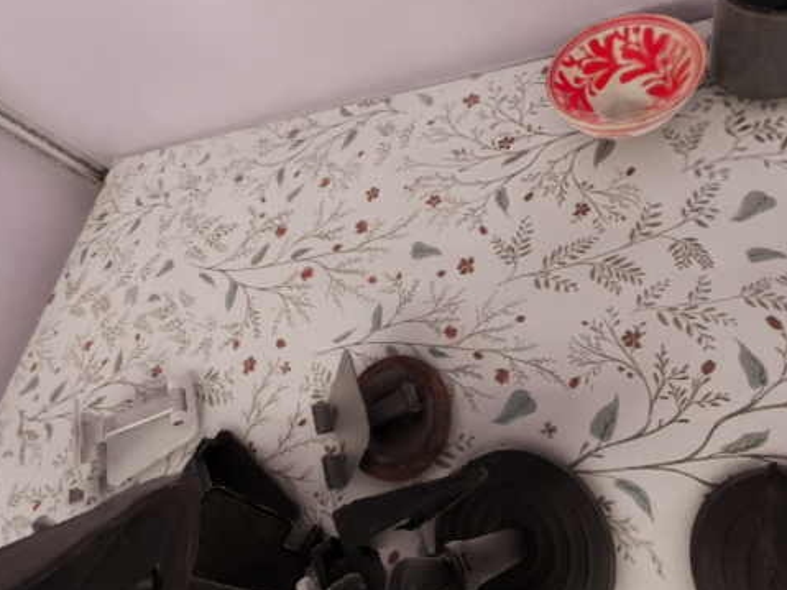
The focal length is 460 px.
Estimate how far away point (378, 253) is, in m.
0.455
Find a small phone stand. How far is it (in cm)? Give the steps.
Location: (395, 442)
Edge pixels: (314, 423), (451, 405)
Size in pixels = sqrt((451 - 314)^2 + (423 - 405)^2) = 138 px
Real size: about 11.6 cm
Depth = focal length * real size / size in pixels = 460 * 11.6 / 138 = 38.7 cm
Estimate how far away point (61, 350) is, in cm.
58.9
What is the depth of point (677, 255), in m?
0.343
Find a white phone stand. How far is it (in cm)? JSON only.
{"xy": [148, 436], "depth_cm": 45.8}
